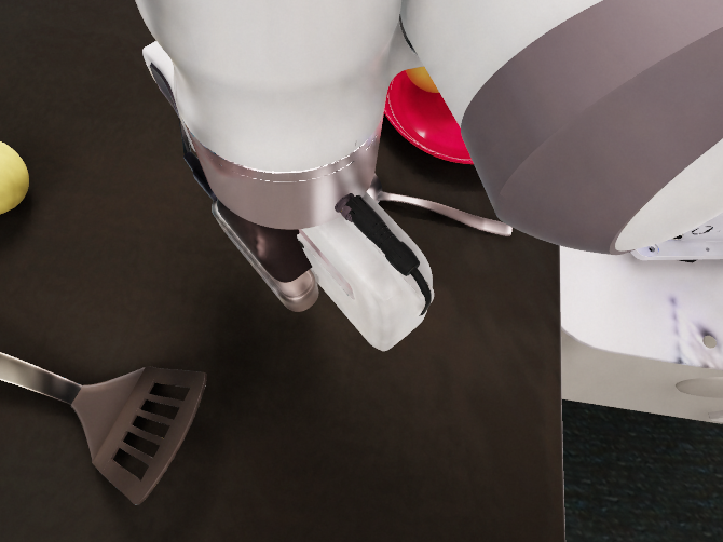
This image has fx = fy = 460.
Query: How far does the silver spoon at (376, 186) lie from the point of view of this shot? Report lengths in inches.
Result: 17.4 inches
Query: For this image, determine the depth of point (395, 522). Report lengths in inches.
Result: 13.1 inches
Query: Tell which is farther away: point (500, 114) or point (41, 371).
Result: point (41, 371)
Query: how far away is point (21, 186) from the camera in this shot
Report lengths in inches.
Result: 15.1 inches
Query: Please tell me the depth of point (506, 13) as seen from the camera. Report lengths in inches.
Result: 4.7 inches
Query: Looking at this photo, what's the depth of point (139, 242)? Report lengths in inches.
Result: 15.9 inches
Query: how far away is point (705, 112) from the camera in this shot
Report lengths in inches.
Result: 3.8 inches
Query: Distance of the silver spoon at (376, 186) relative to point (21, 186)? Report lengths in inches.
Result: 11.6 inches
